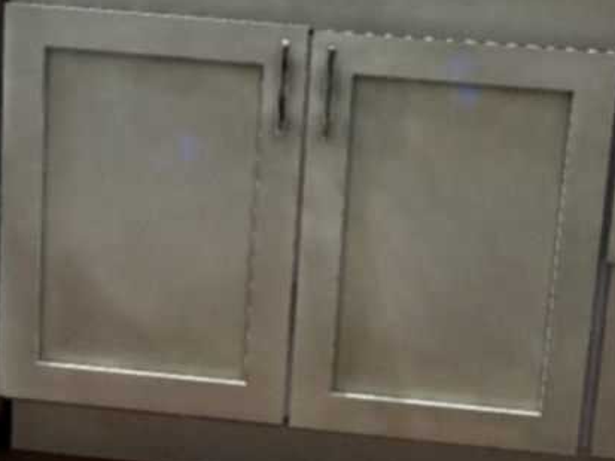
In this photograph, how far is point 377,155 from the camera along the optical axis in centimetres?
242.0

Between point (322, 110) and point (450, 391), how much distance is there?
1.462 feet

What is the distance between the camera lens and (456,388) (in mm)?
2506

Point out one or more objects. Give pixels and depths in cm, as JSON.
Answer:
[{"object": "cabinet door", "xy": [149, 237], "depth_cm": 248.3}]

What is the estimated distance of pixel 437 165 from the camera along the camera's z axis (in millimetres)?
2416

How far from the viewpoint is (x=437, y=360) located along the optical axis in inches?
98.29

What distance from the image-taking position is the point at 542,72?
2.36 metres

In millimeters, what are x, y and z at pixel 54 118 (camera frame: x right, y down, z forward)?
(-354, -157, 2446)

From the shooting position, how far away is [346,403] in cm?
252.0

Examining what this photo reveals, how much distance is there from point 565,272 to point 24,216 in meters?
0.76

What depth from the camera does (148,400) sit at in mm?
2545

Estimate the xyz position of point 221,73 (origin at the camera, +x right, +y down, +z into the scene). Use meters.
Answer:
(-0.119, -0.216, 2.406)

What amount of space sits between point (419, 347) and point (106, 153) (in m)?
0.52

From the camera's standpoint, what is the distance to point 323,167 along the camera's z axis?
95.43 inches
